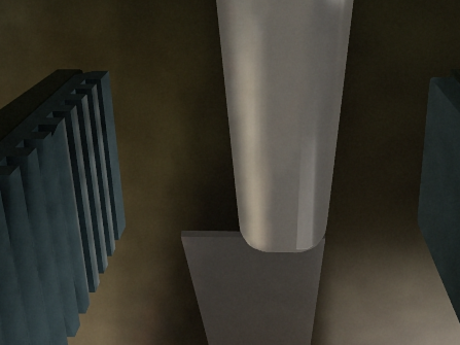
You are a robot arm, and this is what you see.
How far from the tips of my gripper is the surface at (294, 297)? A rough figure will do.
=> roughly 9 cm
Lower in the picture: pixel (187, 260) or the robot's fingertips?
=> Pixel (187, 260) is lower in the picture.
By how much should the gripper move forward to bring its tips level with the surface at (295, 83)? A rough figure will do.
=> 1 cm ahead.
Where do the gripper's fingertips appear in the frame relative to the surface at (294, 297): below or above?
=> In the frame, the gripper's fingertips are above the surface at (294, 297).
